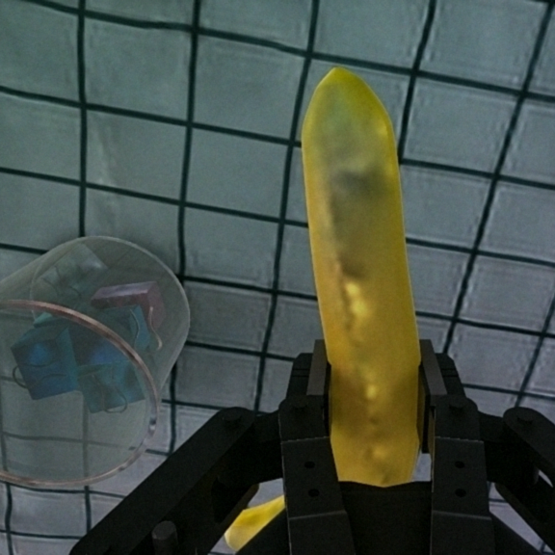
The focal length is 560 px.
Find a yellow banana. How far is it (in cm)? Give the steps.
Pixel: (378, 418)
Edges: (315, 281), (408, 272)
Size in pixels = sqrt((408 - 315)^2 + (281 - 272)^2) = 93 px
Physical size ≈ 2.9 cm
Depth = focal length * physical size / size in pixels = 560 * 2.9 / 93 = 17.5 cm
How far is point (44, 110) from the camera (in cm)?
25.0
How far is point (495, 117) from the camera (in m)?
0.252
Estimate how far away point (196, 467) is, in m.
0.138
